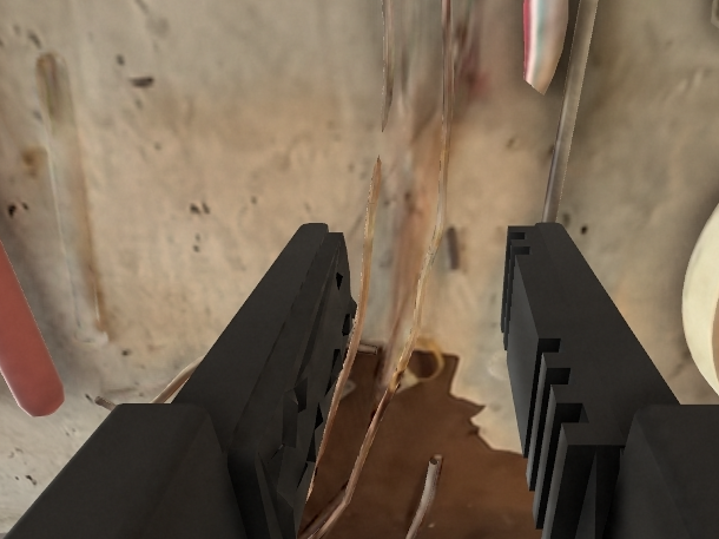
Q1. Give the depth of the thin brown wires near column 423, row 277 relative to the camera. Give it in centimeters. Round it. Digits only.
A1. 14

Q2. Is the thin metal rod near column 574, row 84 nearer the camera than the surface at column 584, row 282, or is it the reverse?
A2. surface at column 584, row 282

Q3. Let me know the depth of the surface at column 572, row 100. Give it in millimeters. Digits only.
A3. 116

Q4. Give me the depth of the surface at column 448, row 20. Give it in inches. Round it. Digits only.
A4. 5

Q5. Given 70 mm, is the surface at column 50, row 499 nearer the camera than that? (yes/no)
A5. Yes.

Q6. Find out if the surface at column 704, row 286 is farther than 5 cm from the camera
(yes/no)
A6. Yes.

